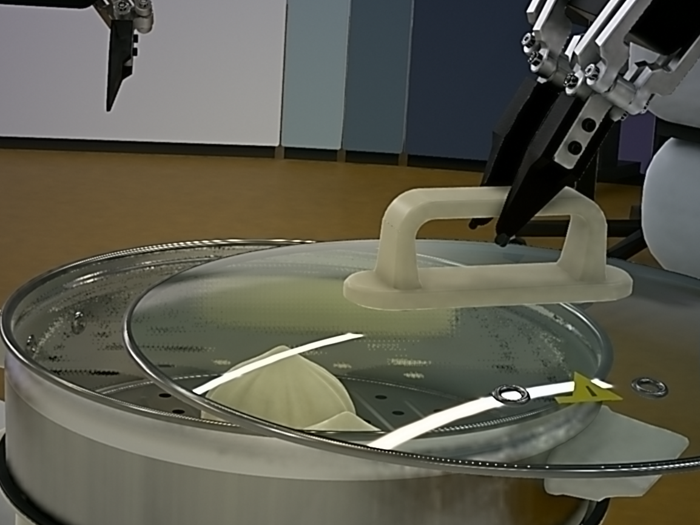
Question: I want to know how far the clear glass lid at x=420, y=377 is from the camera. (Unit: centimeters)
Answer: Along the camera's viewing axis, the clear glass lid at x=420, y=377 is 77 cm out.

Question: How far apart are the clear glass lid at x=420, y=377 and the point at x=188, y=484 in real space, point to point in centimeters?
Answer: The vector from the clear glass lid at x=420, y=377 to the point at x=188, y=484 has a length of 19 cm.

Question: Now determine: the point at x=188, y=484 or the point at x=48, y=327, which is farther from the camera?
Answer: Of the point at x=188, y=484 and the point at x=48, y=327, the more distant from the viewpoint is the point at x=48, y=327.

